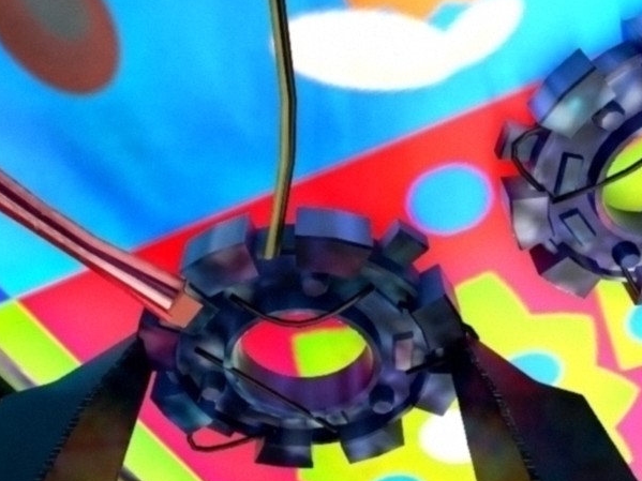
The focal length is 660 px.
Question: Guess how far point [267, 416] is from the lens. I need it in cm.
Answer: Depth: 13.9 centimeters.

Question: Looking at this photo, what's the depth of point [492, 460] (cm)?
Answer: Roughly 9.5 centimeters from the viewpoint.

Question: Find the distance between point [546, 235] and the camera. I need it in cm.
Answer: It's about 13.3 centimeters away.

